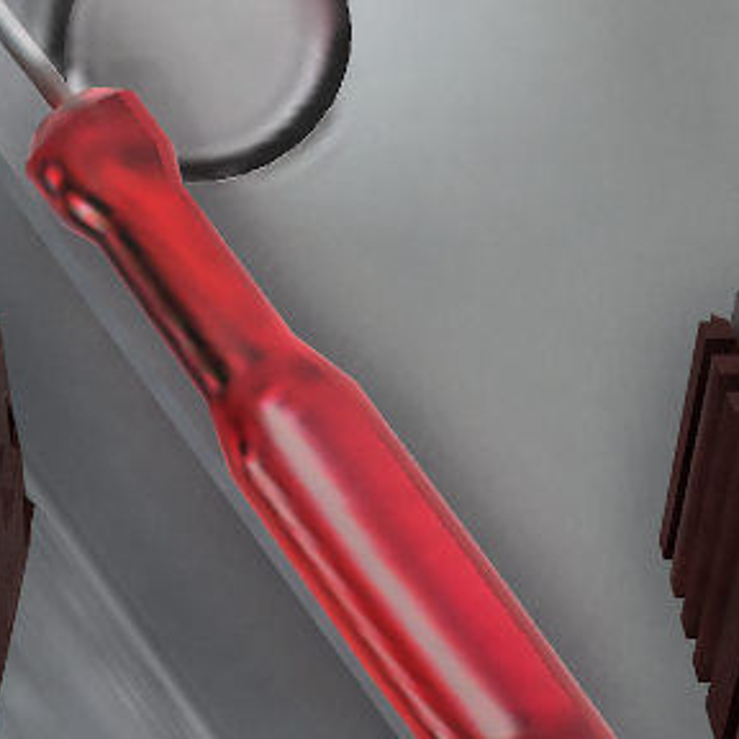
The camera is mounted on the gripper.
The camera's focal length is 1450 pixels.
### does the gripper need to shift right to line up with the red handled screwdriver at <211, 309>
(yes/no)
No

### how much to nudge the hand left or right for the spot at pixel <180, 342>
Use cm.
Left: 1.3 centimetres

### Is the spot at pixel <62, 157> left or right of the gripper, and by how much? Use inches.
Left: 0.9 inches

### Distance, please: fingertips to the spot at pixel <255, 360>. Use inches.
0.4 inches

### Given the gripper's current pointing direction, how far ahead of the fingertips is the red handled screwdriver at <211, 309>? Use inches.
0.4 inches

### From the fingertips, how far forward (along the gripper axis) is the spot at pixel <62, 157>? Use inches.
0.6 inches

